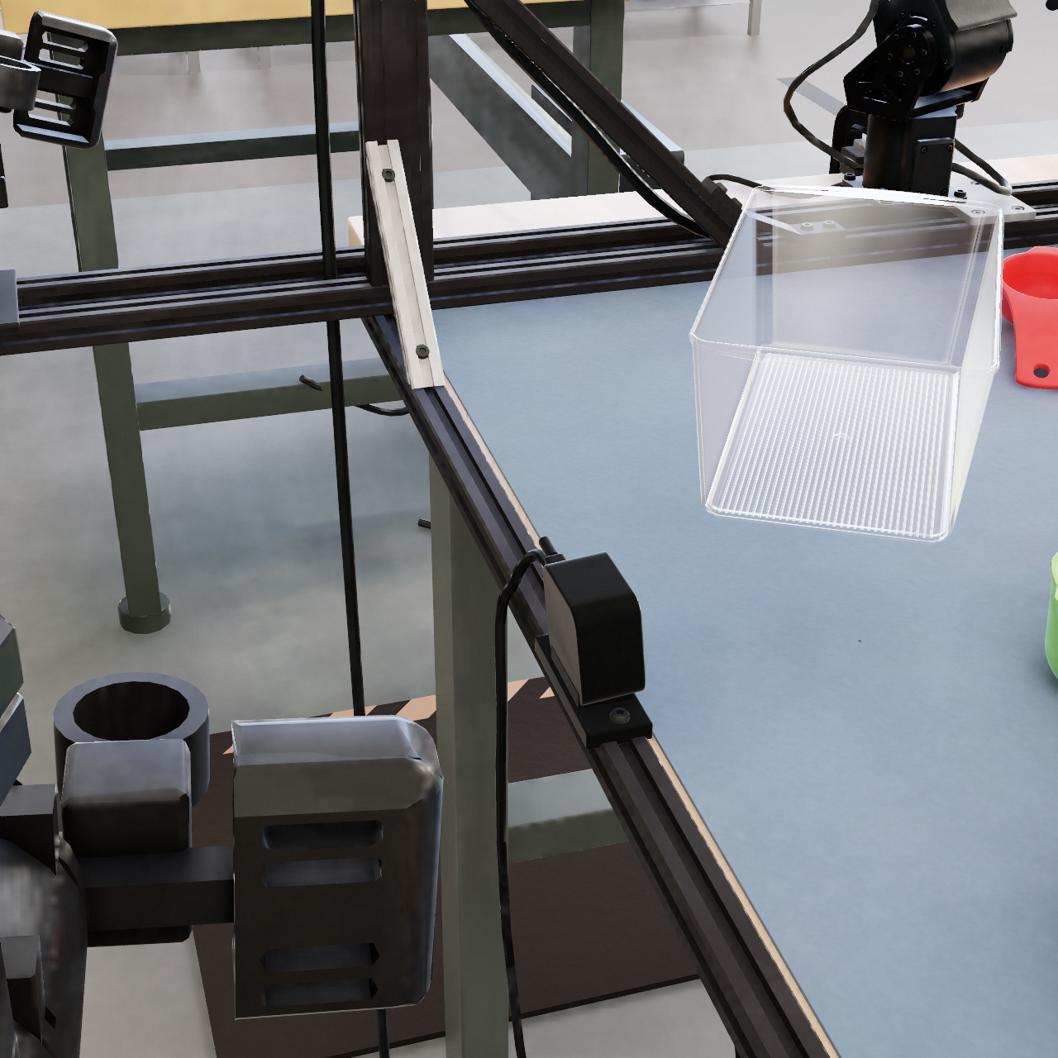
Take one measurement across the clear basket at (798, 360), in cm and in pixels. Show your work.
True span ≈ 13.6 cm
Opposite edges: (689, 339), (993, 377)
Apparent span = √((993 − 689)² + (377 − 339)²) = 306 px
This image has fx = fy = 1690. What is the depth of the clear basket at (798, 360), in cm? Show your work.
Distance from the camera = focal length × true span ÷ apparent span = 1690 × 13.6 ÷ 306 = 75.1 cm
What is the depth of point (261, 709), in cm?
213.2
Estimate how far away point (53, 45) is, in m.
0.82
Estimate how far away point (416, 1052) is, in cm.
164.3
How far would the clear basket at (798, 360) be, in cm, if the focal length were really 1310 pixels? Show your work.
Distance from the camera = focal length × true span ÷ apparent span = 1310 × 13.6 ÷ 306 = 58.2 cm
